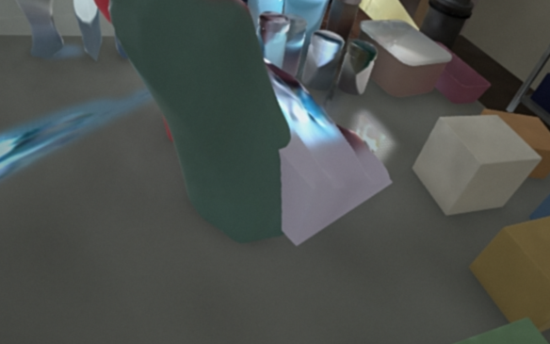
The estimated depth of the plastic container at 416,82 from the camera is 26.9 inches.
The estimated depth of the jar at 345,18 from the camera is 29.0 inches.
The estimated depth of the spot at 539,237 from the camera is 15.1 inches.
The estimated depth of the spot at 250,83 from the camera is 14.0 inches.
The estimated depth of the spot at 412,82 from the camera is 26.7 inches.
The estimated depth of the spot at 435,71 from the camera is 27.0 inches.
